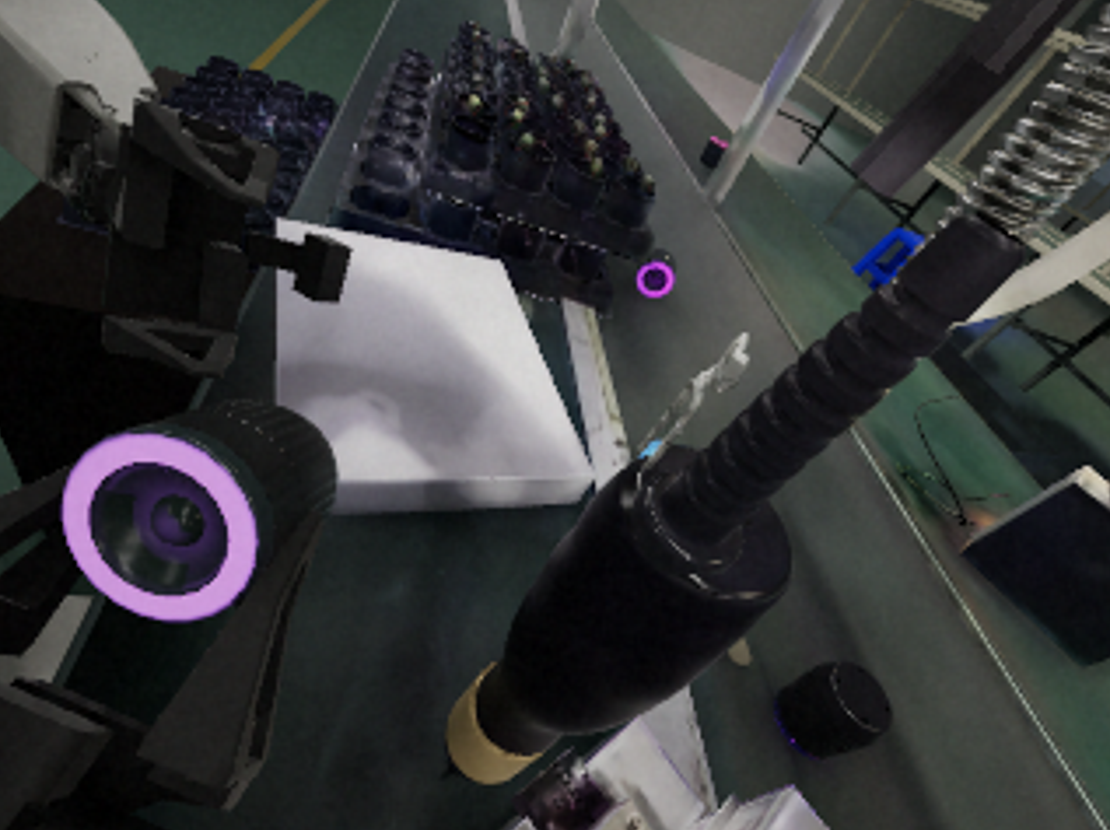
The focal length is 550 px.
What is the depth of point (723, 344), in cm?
85.6
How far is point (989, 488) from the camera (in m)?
0.843
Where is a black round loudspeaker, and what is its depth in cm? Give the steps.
Pixel: (218, 502)
Endpoints: (175, 417), (233, 605)
Apparent span = √((233 - 175)² + (605 - 417)²) = 197 px
Physical span ≈ 5.5 cm
Distance = focal length × physical span / apparent span = 550 × 5.5 / 197 = 15.4 cm
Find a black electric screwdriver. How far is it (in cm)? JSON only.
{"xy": [649, 618], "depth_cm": 10.4}
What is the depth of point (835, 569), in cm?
59.4
